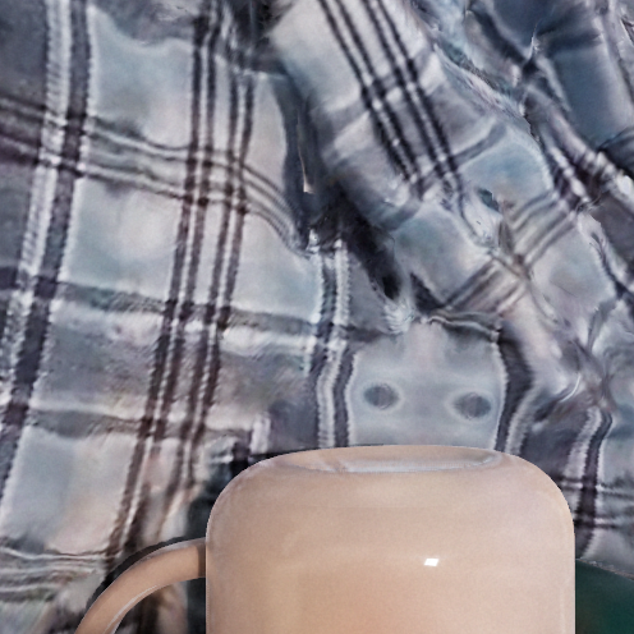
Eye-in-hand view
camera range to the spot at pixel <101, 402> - 7.3 inches
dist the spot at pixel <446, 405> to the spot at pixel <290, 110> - 3.9 inches
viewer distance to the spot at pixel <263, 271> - 8.0 inches
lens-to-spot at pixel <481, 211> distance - 8.4 inches
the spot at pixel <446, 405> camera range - 8.3 inches
